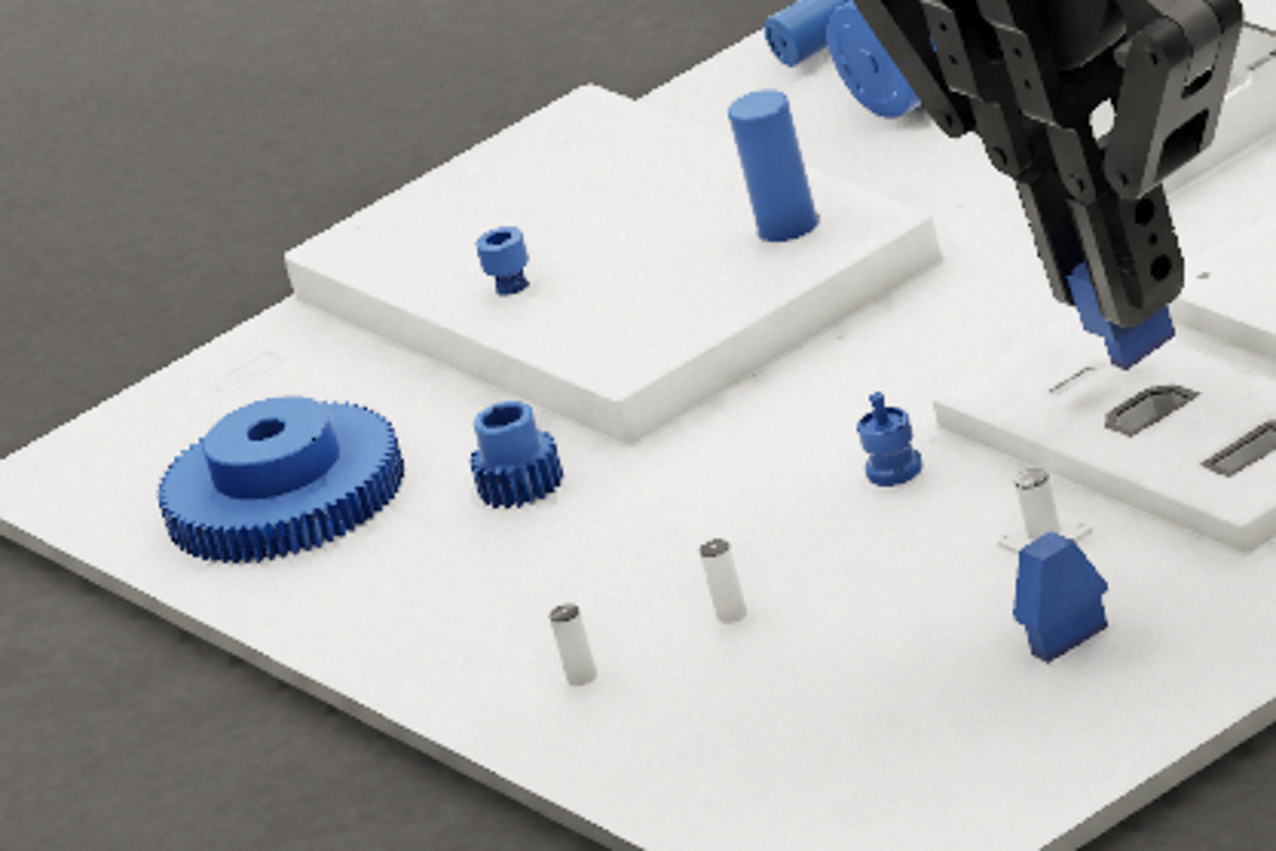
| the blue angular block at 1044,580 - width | 0.02 m |
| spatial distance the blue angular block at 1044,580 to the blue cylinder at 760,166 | 0.22 m |
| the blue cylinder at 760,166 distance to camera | 1.81 m |
